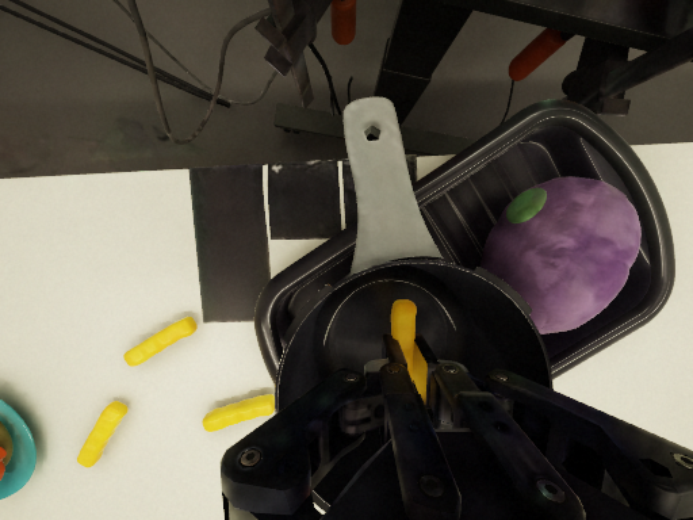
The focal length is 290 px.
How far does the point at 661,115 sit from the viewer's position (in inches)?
36.72

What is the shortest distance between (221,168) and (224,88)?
91.4cm

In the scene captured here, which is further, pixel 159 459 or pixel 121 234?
pixel 159 459

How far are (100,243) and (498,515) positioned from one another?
253 millimetres

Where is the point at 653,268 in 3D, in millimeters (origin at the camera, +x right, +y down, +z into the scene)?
(186, 5, 176)

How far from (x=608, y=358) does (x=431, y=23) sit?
37.1cm

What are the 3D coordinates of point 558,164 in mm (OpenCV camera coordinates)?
(138, -62, 190)

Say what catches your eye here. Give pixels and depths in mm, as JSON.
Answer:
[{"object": "teal plate", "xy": [14, 423], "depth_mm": 206}, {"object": "yellow fry", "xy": [108, 421], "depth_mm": 204}, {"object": "purple vegetable", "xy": [579, 259], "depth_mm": 136}]

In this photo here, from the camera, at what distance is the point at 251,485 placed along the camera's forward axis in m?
0.069

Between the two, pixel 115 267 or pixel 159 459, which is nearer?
pixel 115 267

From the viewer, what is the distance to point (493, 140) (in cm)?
16.2

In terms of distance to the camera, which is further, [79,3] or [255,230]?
[79,3]

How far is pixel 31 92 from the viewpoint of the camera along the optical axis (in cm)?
90.9

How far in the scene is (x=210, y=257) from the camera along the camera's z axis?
201 mm

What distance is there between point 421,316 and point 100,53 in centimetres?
124.8

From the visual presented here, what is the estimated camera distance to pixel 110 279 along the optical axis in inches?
7.99

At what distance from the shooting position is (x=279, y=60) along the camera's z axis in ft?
0.835

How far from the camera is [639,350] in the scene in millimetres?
212
